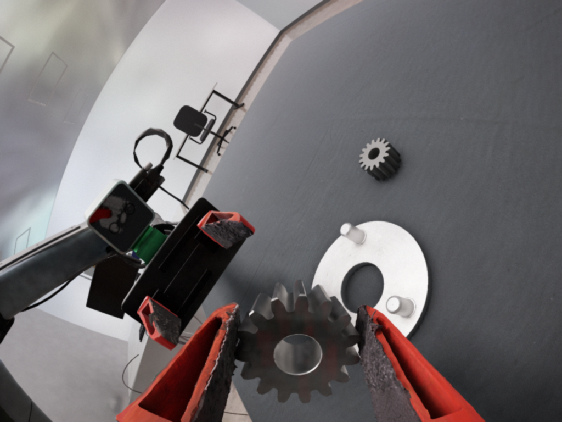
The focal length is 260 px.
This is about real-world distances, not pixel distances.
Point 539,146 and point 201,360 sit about 10.6 in from each other.
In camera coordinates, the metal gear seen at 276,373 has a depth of 2.9 in.
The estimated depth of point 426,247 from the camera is 7.9 in.
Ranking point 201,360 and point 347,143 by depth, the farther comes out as point 347,143.
